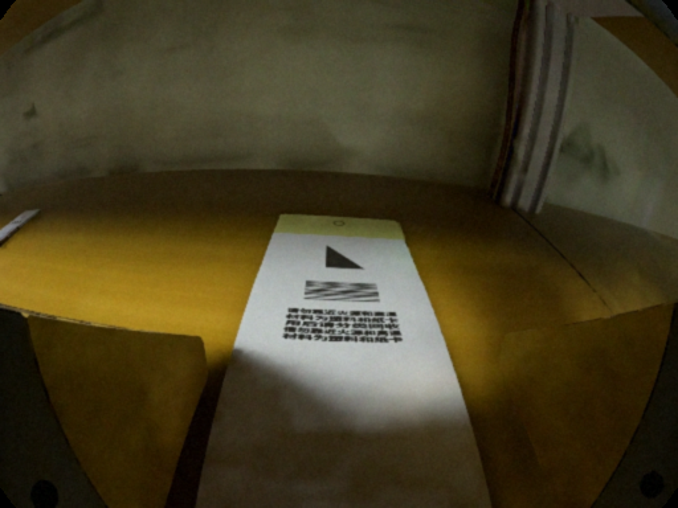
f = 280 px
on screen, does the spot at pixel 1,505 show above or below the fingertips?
below
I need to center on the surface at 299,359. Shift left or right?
left
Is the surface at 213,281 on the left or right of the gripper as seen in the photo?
left
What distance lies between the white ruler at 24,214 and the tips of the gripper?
350 mm
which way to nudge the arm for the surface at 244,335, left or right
left
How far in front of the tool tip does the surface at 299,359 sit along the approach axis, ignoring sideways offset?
6 mm
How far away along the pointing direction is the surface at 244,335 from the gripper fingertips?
12 mm
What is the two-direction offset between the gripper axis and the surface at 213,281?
left 65 mm / up 14 mm
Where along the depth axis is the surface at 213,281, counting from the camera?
124 mm
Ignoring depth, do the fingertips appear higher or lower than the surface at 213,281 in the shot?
lower
